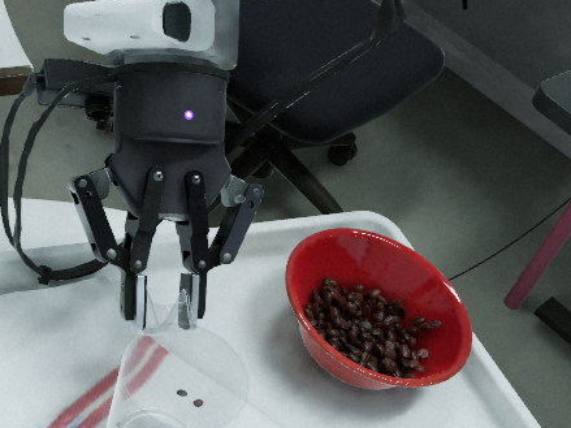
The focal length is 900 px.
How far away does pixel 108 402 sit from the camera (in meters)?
0.632

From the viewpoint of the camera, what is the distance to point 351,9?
1864mm

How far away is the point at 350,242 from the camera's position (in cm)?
78.1

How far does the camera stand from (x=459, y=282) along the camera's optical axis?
2046mm

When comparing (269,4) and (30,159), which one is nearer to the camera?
(269,4)

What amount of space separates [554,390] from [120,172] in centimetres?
152.1

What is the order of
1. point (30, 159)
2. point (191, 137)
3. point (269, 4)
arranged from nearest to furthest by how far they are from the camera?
1. point (191, 137)
2. point (269, 4)
3. point (30, 159)

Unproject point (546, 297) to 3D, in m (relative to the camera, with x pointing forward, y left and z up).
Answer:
(2.112, -0.606, -0.193)

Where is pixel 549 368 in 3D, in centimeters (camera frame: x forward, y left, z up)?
(193.5, -56.1, -32.9)

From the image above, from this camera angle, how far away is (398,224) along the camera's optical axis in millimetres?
2131

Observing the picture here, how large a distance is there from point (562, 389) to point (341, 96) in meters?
0.805

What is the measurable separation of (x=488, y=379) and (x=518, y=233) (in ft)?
5.127

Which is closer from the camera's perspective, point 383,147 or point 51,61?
point 51,61

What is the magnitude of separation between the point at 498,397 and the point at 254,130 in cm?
32.3

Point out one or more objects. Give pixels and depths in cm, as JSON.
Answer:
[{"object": "clear cup", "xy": [169, 357], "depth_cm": 59.7}]

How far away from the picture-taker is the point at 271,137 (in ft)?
6.351

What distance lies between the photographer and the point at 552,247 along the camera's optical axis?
1.914 metres

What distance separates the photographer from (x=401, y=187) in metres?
2.242
